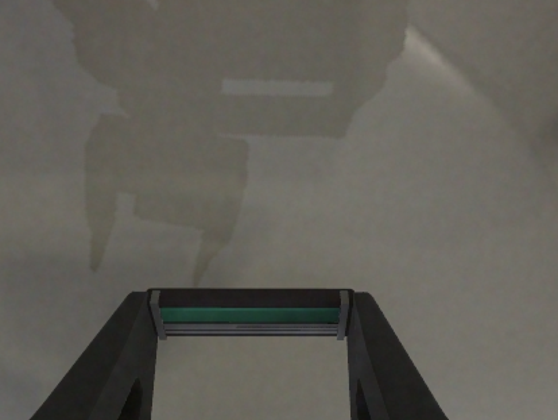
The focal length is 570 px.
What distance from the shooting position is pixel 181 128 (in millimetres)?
119

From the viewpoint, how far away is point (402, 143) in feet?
0.39

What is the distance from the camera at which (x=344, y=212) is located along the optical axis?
0.442ft

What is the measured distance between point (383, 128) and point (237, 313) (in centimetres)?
4.8

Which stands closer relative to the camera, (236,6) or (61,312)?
(236,6)

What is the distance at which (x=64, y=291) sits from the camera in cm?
15.8

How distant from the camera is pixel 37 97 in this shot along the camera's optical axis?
0.376 ft

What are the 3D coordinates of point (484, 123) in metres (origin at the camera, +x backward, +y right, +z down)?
(-0.116, 0.042, -0.018)

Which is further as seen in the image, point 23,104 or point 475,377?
point 475,377

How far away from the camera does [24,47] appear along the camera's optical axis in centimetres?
10.7

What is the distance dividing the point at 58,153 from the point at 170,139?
2.5cm

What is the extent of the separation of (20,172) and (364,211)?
0.08 meters

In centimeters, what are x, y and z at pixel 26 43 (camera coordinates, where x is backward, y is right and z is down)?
(-10.6, -4.7, -3.1)

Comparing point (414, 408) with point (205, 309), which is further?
point (205, 309)

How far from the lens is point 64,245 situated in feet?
0.47

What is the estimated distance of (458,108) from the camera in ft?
0.37

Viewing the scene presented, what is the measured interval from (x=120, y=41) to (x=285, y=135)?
37mm
